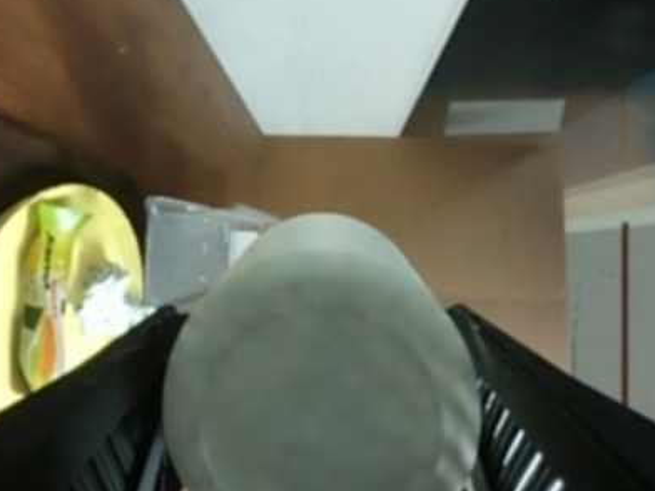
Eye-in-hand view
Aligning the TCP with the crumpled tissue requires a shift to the left.
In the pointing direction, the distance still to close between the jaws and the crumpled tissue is 171 millimeters.
